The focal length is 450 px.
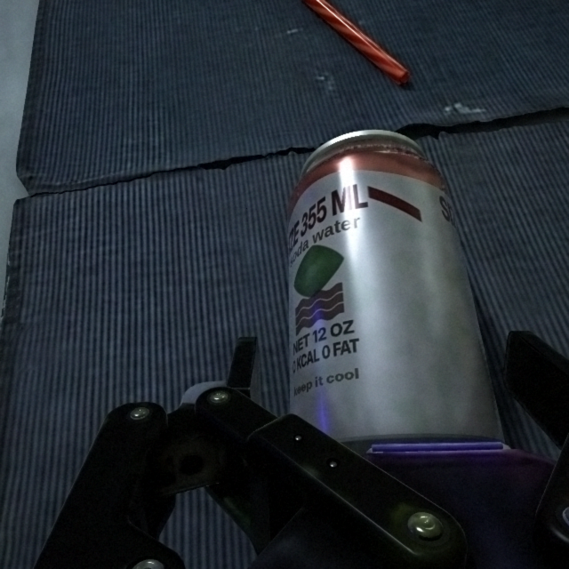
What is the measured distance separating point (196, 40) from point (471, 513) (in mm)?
311

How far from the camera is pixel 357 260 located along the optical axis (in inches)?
5.55

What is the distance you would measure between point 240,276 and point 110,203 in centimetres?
8.4

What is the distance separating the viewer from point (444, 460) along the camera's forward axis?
9.0 centimetres

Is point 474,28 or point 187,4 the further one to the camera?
point 187,4

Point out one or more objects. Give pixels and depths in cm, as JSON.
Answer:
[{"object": "red straw", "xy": [322, 10], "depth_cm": 29.6}]

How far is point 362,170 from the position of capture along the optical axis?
0.513 feet

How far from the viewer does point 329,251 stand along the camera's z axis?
0.485ft

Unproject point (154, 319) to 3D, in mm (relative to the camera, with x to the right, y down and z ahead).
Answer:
(-59, 16, 205)

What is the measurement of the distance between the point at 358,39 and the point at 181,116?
120 millimetres

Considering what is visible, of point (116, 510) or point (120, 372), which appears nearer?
point (116, 510)

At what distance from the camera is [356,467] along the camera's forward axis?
8.0 centimetres

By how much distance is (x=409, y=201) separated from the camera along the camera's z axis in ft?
0.49

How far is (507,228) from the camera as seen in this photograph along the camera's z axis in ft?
0.72

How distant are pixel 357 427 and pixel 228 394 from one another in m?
0.04

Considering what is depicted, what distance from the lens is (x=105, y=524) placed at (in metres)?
0.07

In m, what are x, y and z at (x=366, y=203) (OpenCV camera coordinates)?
(0.027, -0.027, 0.150)

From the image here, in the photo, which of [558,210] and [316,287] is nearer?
[316,287]
